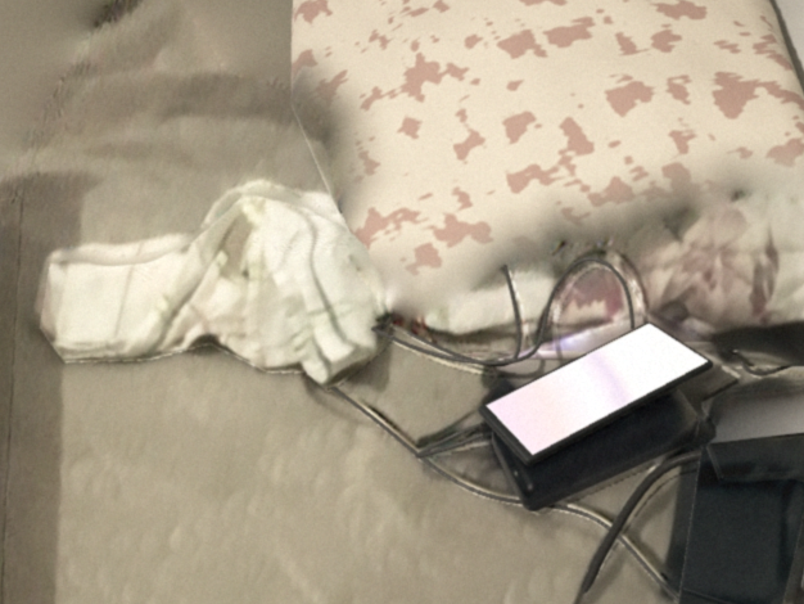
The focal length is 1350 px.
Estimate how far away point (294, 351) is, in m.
1.05
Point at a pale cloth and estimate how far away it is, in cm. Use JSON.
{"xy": [305, 282], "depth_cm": 106.9}
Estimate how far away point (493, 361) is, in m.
1.02
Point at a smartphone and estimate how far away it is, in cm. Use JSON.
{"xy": [576, 413], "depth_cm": 97.4}
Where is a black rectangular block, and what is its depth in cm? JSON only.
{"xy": [665, 415], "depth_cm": 98.1}
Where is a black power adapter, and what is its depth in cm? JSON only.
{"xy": [744, 576], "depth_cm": 89.1}
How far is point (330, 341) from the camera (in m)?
1.04
